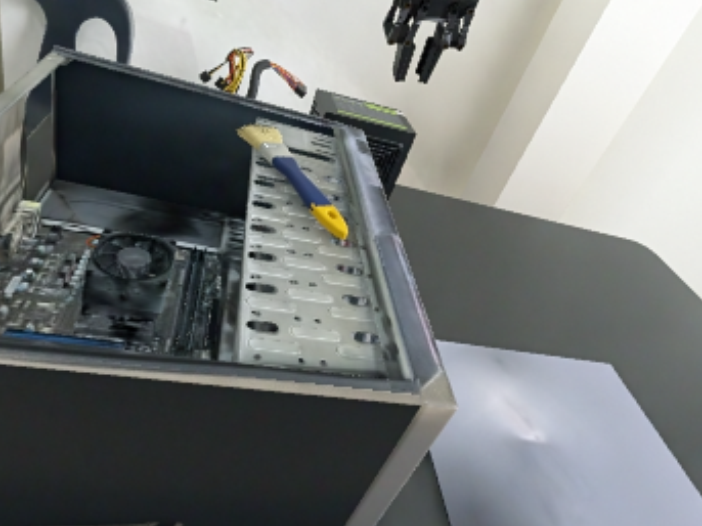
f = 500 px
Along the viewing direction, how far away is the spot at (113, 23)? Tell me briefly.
Depth: 123.3cm.
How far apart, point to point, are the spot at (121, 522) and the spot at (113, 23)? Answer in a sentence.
I'd say 125.6cm.
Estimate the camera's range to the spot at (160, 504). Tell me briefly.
Roughly 33.2cm from the viewpoint.
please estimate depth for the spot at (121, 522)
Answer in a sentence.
That's 34.1cm.
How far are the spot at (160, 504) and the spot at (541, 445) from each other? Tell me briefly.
~39.5cm
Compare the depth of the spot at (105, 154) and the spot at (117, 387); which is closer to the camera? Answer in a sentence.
The spot at (117, 387) is closer to the camera.
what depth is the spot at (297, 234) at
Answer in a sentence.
The spot at (297, 234) sits about 42.3cm away.
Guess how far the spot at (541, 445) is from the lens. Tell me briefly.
Somewhere near 54.5cm.
